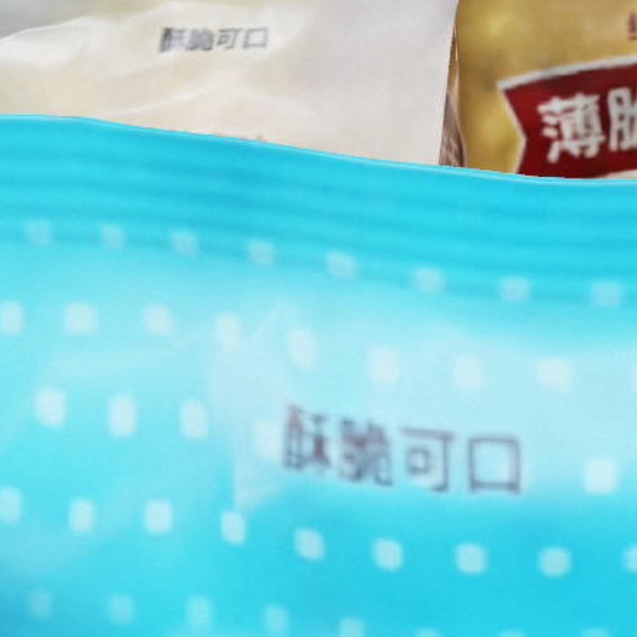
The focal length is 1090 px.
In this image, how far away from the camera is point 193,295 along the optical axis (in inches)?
3.61

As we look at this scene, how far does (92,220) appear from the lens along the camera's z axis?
90 millimetres

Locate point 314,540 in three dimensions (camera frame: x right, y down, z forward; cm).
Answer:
(0.0, 1.8, 8.8)

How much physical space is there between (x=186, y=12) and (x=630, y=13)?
0.098 meters

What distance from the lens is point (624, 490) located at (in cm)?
8.5

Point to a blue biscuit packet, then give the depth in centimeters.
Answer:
[500, 566], 8.6 centimeters

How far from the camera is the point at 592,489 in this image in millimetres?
85

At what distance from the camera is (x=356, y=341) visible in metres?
0.088

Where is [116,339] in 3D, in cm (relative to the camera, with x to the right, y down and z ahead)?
(-1.7, 0.2, 9.2)

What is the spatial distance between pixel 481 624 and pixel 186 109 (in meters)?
0.116

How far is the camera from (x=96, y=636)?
0.090 metres

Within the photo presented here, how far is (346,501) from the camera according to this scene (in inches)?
3.45

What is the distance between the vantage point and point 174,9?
0.604 feet

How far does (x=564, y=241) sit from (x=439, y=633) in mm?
33
